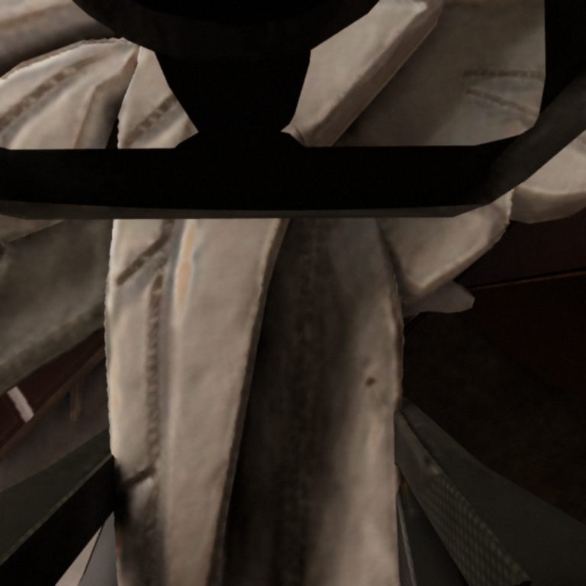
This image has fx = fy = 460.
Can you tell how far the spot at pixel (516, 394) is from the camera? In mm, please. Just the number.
715
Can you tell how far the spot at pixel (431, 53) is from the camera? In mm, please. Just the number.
107
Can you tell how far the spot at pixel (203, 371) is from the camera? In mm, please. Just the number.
78
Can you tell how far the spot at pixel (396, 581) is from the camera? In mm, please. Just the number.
92
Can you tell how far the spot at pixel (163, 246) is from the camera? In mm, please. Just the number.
80
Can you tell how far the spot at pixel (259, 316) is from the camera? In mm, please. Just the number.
81
